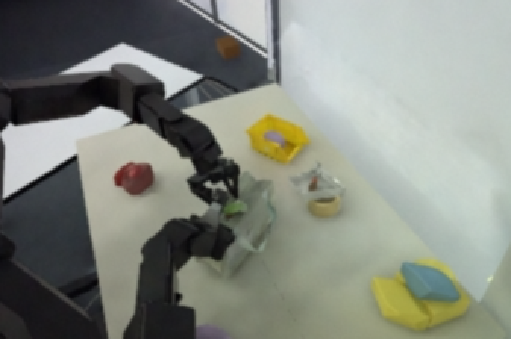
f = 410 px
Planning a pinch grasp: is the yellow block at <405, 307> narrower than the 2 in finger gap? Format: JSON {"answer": false}
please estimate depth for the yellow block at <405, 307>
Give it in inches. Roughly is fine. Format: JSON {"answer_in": 35}
